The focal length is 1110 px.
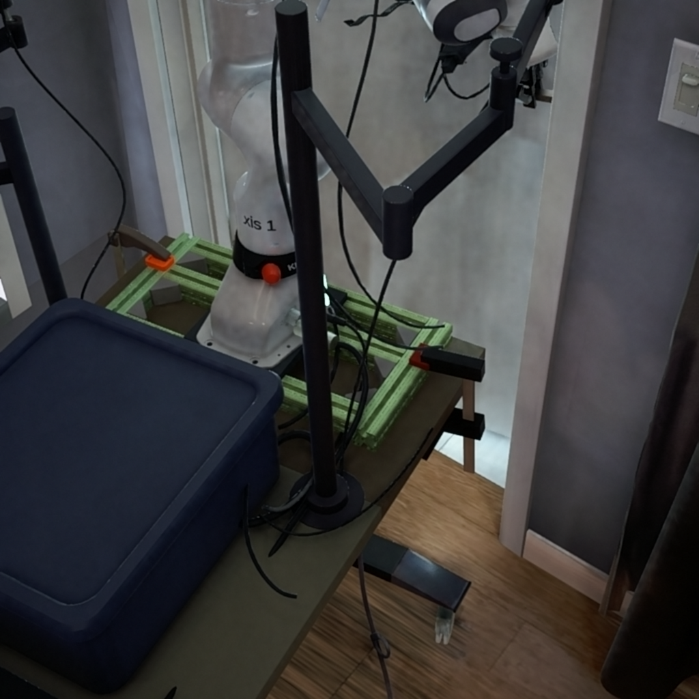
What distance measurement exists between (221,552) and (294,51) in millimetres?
691

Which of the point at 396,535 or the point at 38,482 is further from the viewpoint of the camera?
the point at 396,535

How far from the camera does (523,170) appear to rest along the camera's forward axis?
79.39 inches

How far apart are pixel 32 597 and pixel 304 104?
60.7 cm

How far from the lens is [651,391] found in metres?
1.806

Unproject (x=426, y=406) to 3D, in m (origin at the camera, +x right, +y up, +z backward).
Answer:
(0.113, -0.083, -1.617)

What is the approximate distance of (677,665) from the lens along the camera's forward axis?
1.977 metres

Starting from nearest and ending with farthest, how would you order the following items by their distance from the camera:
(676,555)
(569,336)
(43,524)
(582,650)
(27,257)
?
(43,524), (676,555), (569,336), (582,650), (27,257)

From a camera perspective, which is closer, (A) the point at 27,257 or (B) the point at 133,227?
(A) the point at 27,257

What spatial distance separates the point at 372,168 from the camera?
218.0cm

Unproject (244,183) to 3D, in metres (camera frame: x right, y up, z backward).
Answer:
(-0.146, 0.231, -1.536)

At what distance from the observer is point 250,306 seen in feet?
5.236

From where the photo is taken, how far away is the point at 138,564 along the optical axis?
122.8 centimetres

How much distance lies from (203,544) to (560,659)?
40.27 inches

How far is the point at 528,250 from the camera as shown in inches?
83.98

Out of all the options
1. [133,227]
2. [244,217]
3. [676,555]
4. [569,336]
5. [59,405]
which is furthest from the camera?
[133,227]

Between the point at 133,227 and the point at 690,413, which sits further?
the point at 133,227

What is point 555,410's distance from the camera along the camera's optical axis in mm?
1985

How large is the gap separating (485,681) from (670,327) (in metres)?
0.812

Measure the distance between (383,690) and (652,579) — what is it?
1.931ft

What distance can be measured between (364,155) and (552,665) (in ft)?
3.446

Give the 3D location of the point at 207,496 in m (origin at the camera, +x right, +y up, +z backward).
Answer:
(-0.169, -0.175, -1.320)

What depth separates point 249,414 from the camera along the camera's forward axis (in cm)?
138.2
